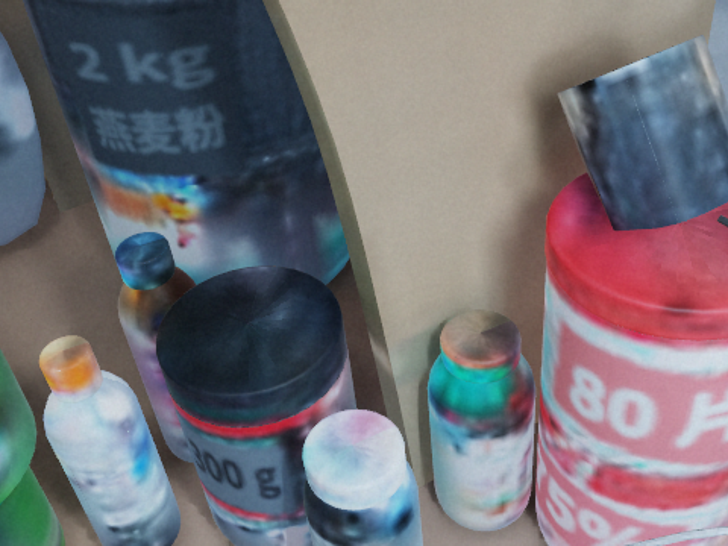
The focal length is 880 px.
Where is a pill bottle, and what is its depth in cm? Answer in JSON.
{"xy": [363, 469], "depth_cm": 34.0}
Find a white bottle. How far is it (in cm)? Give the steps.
Location: (131, 507)
Opposite edges: (72, 486), (156, 449)
Size in the image = sqrt((156 - 72)^2 + (486 - 449)^2) = 92 px
Real size ≈ 4.1 cm
Depth = focal length * real size / size in the image = 880 * 4.1 / 92 = 39.2 cm
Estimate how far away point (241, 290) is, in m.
0.40
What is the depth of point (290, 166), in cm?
51.3
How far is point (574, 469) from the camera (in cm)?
36.4
